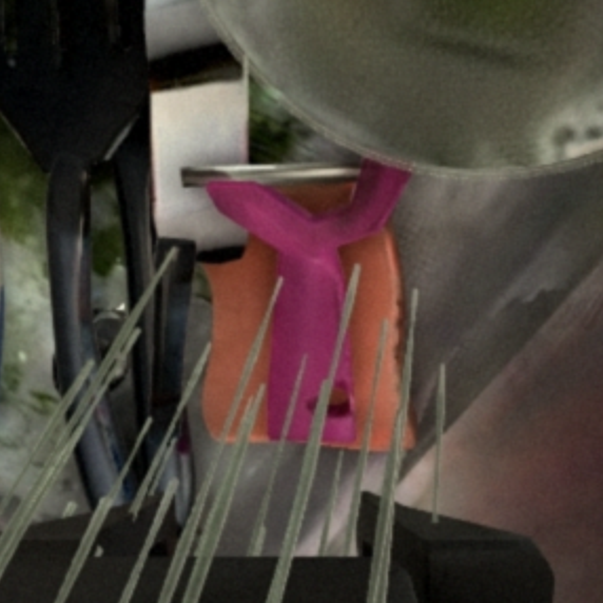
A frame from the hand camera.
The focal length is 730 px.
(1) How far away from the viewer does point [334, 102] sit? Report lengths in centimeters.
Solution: 20.5 centimeters
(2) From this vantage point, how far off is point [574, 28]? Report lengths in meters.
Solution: 0.191 meters
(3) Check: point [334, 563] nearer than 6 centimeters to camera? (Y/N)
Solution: N
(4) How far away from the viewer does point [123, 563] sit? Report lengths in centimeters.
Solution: 10.8 centimeters
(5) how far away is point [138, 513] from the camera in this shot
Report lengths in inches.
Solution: 5.8 inches
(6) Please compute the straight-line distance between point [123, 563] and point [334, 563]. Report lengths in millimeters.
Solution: 32 millimeters
